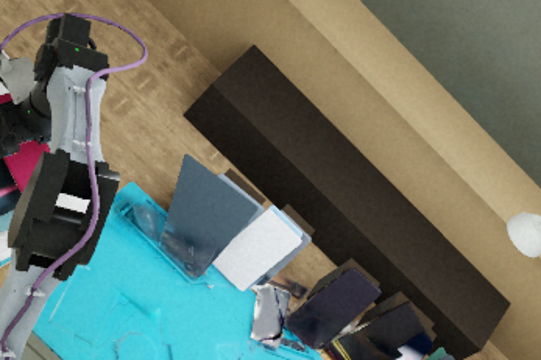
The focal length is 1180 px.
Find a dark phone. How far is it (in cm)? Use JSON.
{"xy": [320, 315], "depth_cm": 191.2}
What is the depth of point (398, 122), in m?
1.92
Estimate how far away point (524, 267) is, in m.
2.00
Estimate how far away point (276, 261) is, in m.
1.87
